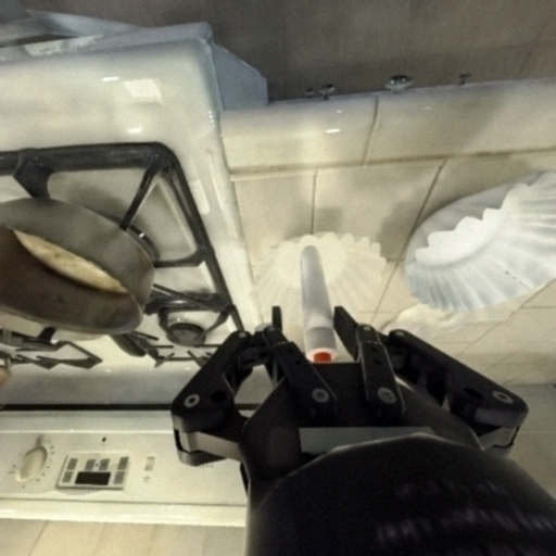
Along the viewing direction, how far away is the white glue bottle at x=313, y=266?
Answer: I'd say 190 millimeters.
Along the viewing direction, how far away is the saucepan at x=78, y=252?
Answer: I'd say 145 millimeters.
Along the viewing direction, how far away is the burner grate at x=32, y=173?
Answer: I'd say 169 millimeters.
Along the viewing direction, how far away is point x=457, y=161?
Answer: I'd say 167 millimeters.
